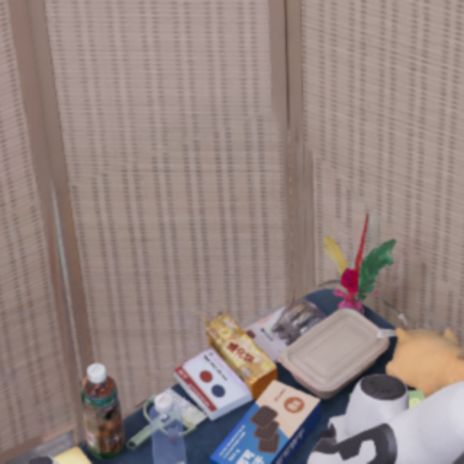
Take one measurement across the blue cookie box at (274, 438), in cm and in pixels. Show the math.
Real size ≈ 10.8 cm
Endpoints: (245, 414), (292, 453)
Size in the image = √((292 − 245)² + (453 − 414)²) = 61 px
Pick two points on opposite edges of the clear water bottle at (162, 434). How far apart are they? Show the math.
Real size ≈ 5.3 cm
Endpoints: (151, 436), (182, 433)
Size in the image = √((182 − 151)² + (436 − 433)²) = 31 px
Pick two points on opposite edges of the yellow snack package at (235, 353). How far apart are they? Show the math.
Real size ≈ 6.1 cm
Endpoints: (226, 362), (252, 340)
Size in the image = √((252 − 226)² + (362 − 340)²) = 34 px
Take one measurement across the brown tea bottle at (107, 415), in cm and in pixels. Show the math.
Real size ≈ 6.4 cm
Endpoints: (84, 419), (121, 414)
Size in the image = √((121 − 84)² + (419 − 414)²) = 37 px
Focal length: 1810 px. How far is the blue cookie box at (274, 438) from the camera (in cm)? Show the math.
Depth = focal length × real size ÷ size in the image = 1810 × 10.8 ÷ 61 = 320.5 cm
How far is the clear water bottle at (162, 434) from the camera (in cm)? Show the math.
Depth = focal length × real size ÷ size in the image = 1810 × 5.3 ÷ 31 = 309.5 cm
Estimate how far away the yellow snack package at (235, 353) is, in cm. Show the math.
Depth = focal length × real size ÷ size in the image = 1810 × 6.1 ÷ 34 = 324.7 cm
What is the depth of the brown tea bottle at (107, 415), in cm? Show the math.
Depth = focal length × real size ÷ size in the image = 1810 × 6.4 ÷ 37 = 313.1 cm
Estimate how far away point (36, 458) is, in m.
2.417
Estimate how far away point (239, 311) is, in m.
3.867
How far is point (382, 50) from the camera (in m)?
3.256
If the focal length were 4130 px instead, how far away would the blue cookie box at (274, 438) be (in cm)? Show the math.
Depth = focal length × real size ÷ size in the image = 4130 × 10.8 ÷ 61 = 731.2 cm
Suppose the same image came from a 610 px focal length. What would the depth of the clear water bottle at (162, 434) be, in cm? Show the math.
Depth = focal length × real size ÷ size in the image = 610 × 5.3 ÷ 31 = 104.3 cm
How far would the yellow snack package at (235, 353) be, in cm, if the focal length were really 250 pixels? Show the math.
Depth = focal length × real size ÷ size in the image = 250 × 6.1 ÷ 34 = 44.9 cm
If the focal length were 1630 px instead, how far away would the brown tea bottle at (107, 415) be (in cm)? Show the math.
Depth = focal length × real size ÷ size in the image = 1630 × 6.4 ÷ 37 = 281.9 cm
